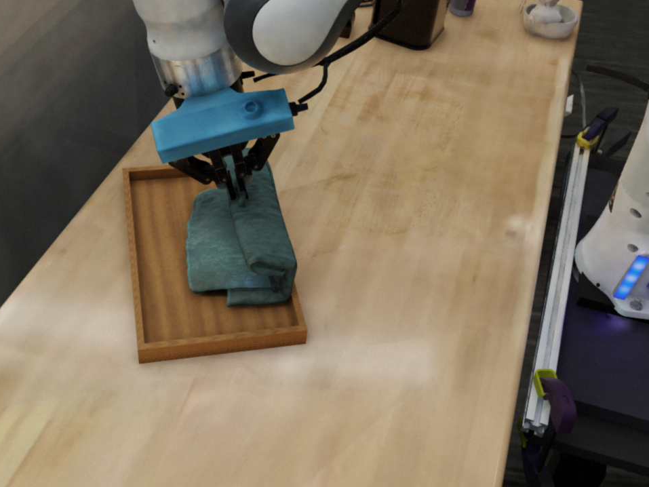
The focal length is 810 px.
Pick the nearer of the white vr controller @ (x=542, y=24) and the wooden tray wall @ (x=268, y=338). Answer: wooden tray wall
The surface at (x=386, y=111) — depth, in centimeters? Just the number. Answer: 129.0
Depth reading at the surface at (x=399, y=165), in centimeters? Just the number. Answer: 119.6
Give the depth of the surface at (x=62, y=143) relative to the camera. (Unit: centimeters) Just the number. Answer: 126.8
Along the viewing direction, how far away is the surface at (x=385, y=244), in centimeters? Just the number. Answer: 107.5
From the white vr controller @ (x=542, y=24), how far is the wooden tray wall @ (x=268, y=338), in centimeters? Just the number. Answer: 88.0
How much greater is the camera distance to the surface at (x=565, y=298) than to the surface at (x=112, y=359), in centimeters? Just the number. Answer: 16.0
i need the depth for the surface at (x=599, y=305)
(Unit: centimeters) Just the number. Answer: 106.1
